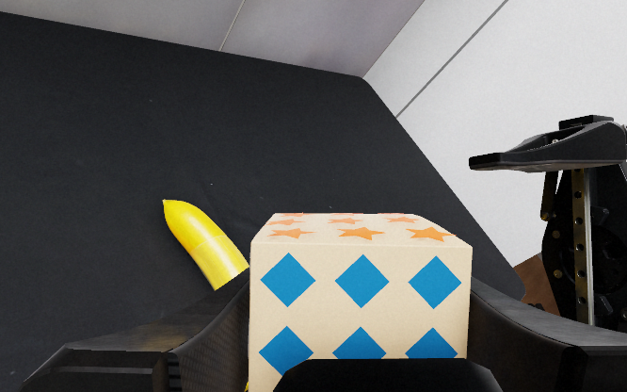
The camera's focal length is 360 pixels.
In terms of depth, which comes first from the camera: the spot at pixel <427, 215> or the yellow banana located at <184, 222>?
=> It looks like the yellow banana located at <184, 222> is nearer.
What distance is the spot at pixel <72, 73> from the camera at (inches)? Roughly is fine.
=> Its depth is about 16 in.
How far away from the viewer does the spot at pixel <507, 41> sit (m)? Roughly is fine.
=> About 0.67 m.
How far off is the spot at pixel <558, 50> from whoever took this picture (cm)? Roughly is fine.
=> 61 cm, roughly.
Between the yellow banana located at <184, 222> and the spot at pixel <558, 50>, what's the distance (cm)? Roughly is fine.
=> Best guess: 67 cm.
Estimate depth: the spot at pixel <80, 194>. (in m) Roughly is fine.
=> About 0.33 m from the camera.
